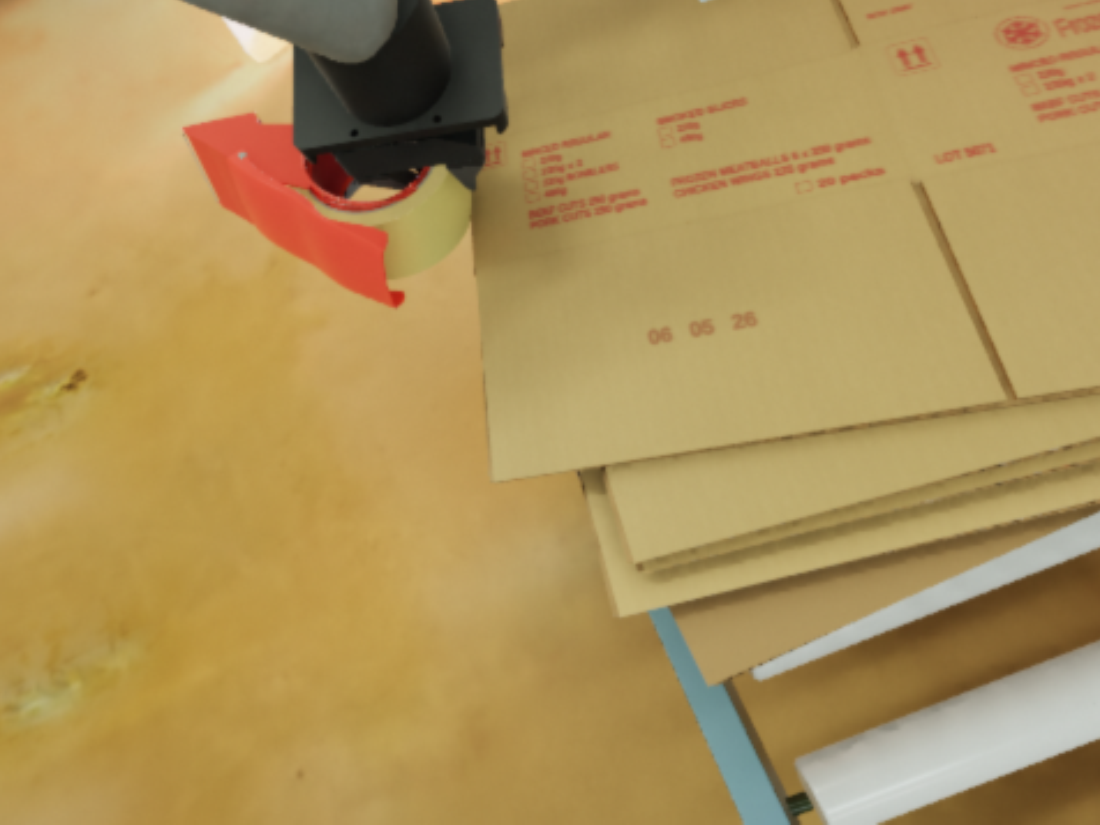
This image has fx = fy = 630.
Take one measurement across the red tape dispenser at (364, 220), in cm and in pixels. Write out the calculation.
Actual span ≈ 16.3 cm
Edges: (206, 178), (457, 246)
Span in the image = √((457 − 206)² + (246 − 178)²) = 260 px
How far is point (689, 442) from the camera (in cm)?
30.7
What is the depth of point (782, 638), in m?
0.301
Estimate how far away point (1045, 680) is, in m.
0.418
